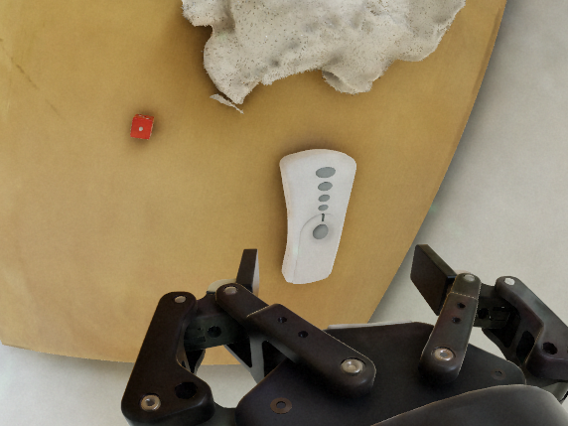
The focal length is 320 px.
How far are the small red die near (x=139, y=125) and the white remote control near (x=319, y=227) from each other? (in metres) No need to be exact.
0.16
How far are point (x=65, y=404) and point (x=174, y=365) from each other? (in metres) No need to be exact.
0.39
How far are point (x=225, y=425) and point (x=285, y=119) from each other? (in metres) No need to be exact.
0.22
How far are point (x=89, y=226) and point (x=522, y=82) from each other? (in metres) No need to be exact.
0.44
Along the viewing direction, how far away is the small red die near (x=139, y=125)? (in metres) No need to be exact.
0.20
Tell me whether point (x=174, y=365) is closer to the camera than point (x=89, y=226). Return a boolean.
true
